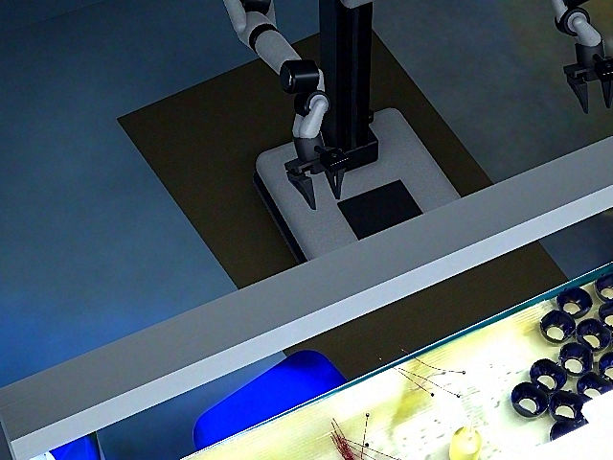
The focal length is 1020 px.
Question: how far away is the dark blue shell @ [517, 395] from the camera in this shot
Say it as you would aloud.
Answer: One hundred eighty-six centimetres.

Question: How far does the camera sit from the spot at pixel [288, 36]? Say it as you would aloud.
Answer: Three hundred fifty-five centimetres.

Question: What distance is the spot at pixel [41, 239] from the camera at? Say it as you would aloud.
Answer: Three hundred four centimetres.

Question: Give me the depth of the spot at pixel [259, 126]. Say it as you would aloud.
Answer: Three hundred twenty-nine centimetres.

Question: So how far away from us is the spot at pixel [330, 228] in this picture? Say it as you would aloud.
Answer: Two hundred eighty centimetres.

